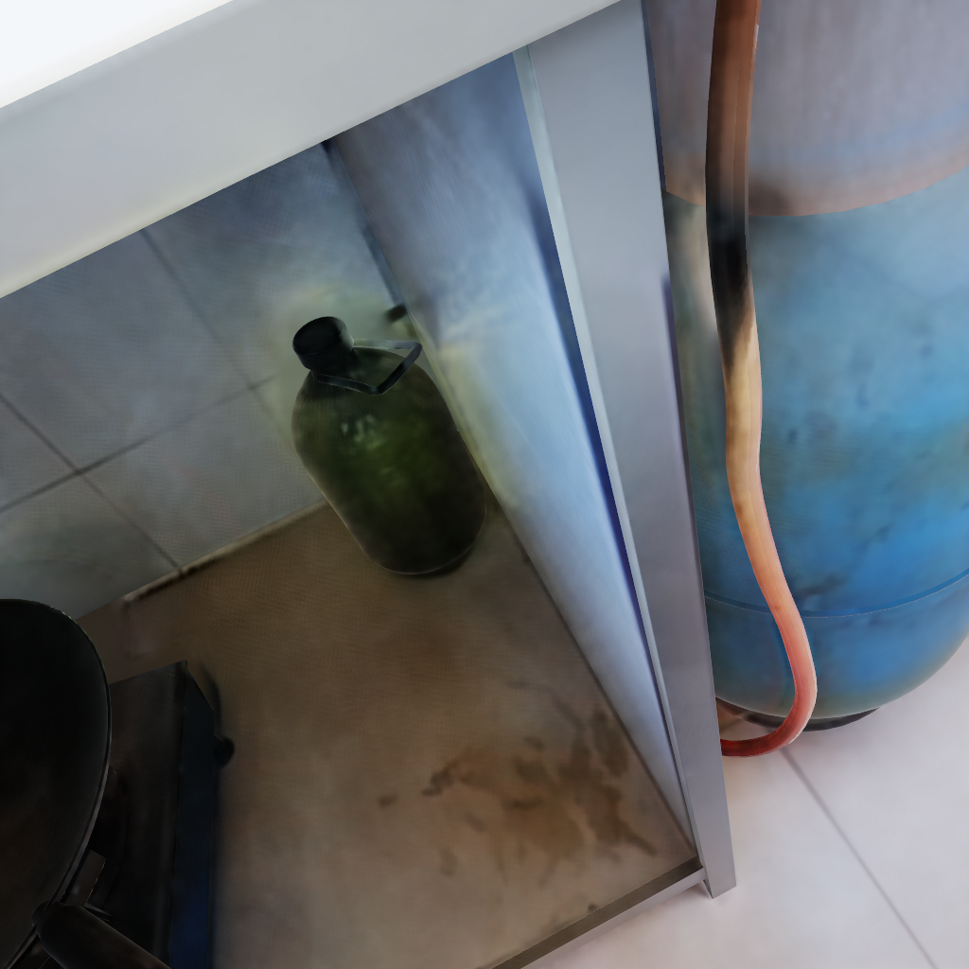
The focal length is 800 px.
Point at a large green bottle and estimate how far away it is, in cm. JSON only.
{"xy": [400, 478], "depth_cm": 75.3}
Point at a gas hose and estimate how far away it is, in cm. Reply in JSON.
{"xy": [746, 356], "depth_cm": 30.2}
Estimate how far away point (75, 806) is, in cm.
63.1
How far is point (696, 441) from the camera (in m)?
0.426
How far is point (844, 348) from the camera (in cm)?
36.8
